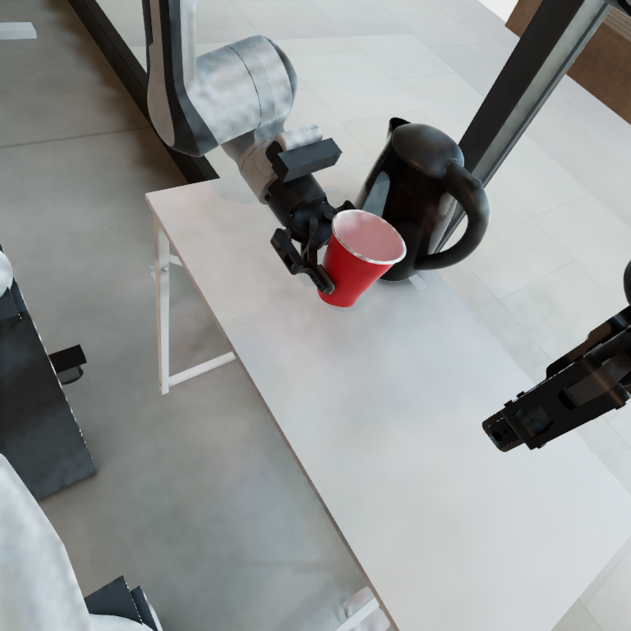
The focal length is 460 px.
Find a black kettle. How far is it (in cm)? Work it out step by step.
Position in the image: (403, 183)
Endpoints: (391, 281), (453, 140)
Size in pixels = √((453 − 391)² + (281 − 140)²) = 154 px
Real size ≈ 23.0 cm
Depth = focal length × real size ÷ size in pixels = 460 × 23.0 ÷ 154 = 68.7 cm
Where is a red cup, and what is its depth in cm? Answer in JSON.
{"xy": [352, 269], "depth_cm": 55.9}
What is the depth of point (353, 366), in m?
0.66
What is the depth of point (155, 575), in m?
1.08
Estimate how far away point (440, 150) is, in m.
0.64
